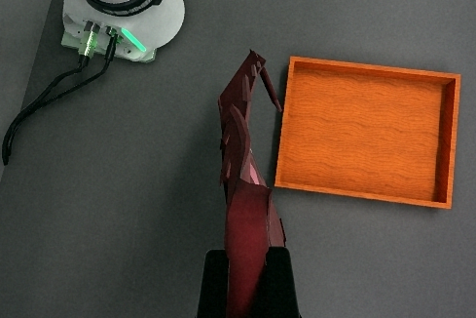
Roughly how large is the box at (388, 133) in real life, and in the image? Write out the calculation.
Actual size: about 28.9 cm
Edges: (282, 121), (455, 141)
Size in pixels = sqrt((455 - 282)^2 + (141 - 121)^2) = 174 px
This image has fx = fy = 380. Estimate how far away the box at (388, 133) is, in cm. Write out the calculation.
Depth = focal length * actual size / size in pixels = 380 * 28.9 / 174 = 63.1 cm
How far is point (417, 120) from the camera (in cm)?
67.0
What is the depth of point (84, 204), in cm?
68.7
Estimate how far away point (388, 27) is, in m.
0.70
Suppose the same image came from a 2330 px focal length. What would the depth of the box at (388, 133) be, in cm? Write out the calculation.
Depth = focal length * actual size / size in pixels = 2330 * 28.9 / 174 = 387.0 cm
